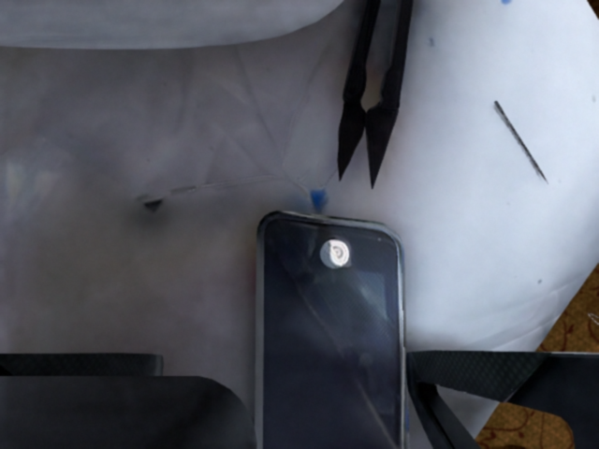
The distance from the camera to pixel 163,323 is 4.7 inches.
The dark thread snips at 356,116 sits 4.8 inches from the camera.
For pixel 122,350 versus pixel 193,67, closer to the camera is pixel 122,350.
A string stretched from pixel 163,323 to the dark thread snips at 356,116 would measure 5.5 inches.
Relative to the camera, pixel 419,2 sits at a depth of 4.9 inches.
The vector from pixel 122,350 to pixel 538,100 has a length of 9.0 inches.
